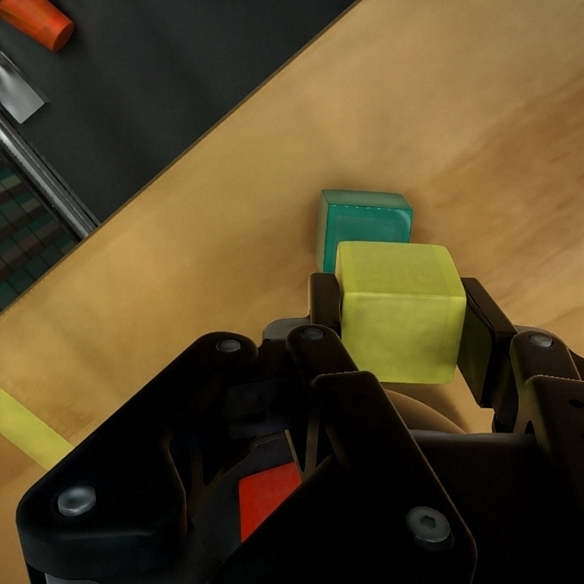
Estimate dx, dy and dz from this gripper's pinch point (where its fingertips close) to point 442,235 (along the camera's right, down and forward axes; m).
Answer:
(0.037, -0.028, 0.075)

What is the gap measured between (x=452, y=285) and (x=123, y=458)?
101 mm

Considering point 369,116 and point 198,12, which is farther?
point 198,12

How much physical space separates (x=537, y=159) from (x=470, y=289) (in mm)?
108

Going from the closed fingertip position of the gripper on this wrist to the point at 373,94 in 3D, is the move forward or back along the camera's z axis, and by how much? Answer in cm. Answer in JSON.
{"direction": "forward", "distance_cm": 5.0}

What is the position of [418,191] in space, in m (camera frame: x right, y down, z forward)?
(0.054, -0.043, 0.236)

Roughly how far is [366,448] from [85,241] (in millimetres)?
199

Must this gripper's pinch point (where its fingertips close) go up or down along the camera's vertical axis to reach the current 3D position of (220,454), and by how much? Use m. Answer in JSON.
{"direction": "down", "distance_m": 0.032}

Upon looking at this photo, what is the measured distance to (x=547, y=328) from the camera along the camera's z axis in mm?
263

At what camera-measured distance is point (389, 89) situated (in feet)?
0.717

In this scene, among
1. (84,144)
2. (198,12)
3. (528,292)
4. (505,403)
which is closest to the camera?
(505,403)

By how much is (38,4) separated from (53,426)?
2.507 feet

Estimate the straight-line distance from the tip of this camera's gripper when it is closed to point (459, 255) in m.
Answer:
0.093

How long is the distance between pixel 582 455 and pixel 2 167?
86.6cm

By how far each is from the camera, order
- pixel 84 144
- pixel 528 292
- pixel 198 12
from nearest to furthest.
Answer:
pixel 528 292 → pixel 198 12 → pixel 84 144

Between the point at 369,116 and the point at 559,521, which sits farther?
the point at 369,116

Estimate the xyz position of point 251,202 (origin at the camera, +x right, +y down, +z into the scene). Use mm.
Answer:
(-18, -39, 238)

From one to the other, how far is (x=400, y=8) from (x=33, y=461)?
284mm

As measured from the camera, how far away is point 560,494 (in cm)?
7.7

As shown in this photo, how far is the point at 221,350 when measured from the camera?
114mm

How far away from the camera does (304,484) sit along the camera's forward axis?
8.6cm

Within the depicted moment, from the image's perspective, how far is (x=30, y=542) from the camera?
2.86 inches

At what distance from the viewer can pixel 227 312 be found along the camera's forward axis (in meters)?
0.260

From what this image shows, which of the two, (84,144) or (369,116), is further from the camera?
(84,144)

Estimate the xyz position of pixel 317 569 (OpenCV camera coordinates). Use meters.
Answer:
(0.003, 0.036, 0.070)

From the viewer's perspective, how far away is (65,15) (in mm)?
866

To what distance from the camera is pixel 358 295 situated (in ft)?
0.481
